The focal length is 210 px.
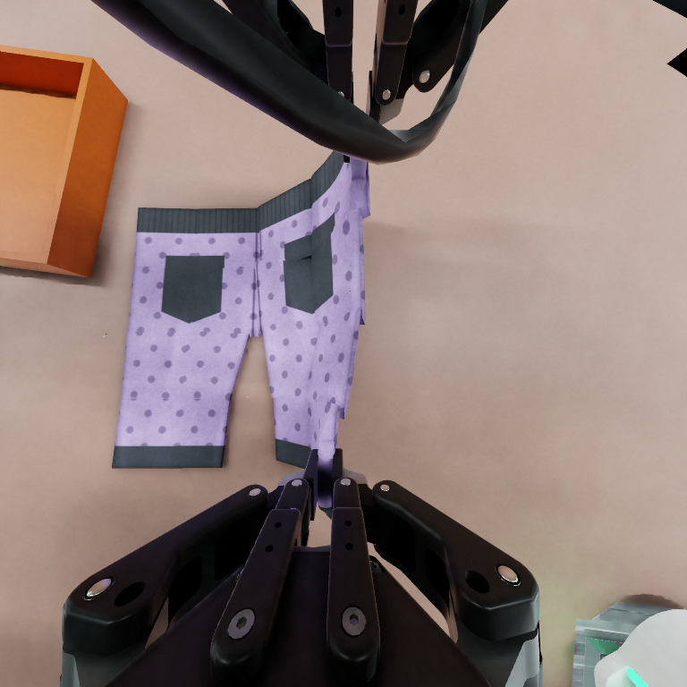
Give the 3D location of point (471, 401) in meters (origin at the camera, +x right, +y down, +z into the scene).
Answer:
(0.154, 0.069, 0.255)

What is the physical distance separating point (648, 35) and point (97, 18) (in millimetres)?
732

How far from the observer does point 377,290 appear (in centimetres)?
26.2

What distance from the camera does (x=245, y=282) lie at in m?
0.254

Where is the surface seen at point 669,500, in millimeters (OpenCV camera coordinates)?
(385, 185, 251)

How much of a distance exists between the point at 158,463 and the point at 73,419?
0.117 meters

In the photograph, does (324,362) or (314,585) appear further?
(324,362)

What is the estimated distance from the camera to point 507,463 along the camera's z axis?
0.251m

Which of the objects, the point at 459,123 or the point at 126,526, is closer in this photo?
the point at 126,526

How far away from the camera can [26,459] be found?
0.800 feet

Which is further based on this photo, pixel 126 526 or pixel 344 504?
pixel 126 526

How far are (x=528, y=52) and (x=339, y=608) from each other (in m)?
0.564

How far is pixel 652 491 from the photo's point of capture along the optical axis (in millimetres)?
252

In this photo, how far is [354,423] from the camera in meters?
0.252

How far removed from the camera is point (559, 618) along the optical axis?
242mm

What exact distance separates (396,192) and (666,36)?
0.434 m

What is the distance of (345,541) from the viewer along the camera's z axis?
6.8 cm
